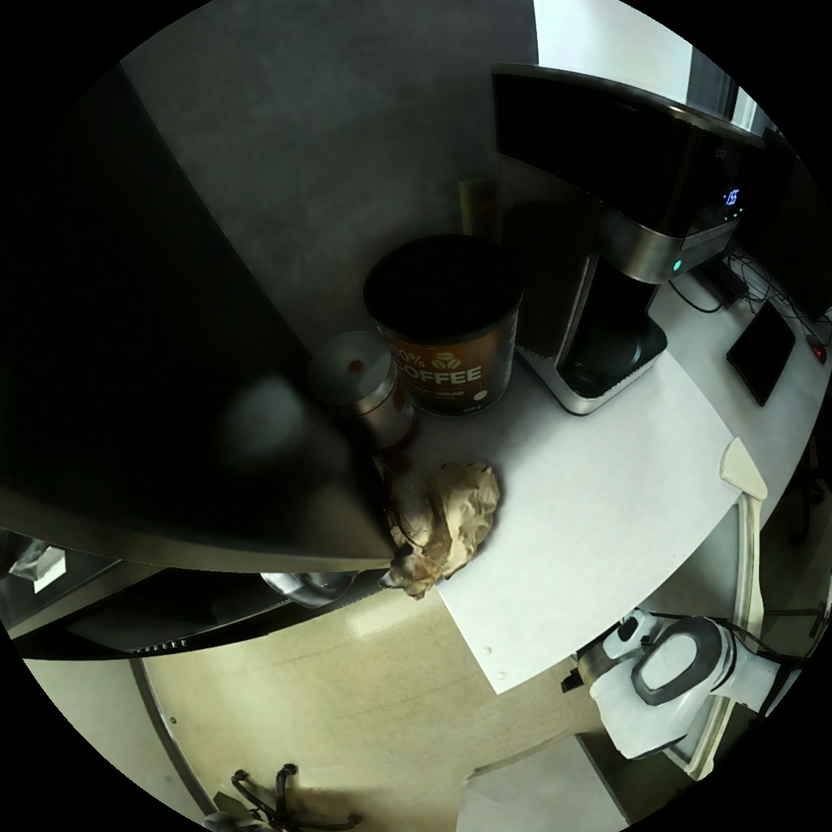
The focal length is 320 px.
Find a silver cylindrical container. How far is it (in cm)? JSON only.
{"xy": [384, 423], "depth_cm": 32.6}
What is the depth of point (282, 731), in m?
0.81
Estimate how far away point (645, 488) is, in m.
0.32
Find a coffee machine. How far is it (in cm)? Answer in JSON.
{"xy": [626, 175], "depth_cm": 12.9}
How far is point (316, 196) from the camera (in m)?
0.28
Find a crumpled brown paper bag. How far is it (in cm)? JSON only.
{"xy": [458, 494], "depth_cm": 30.9}
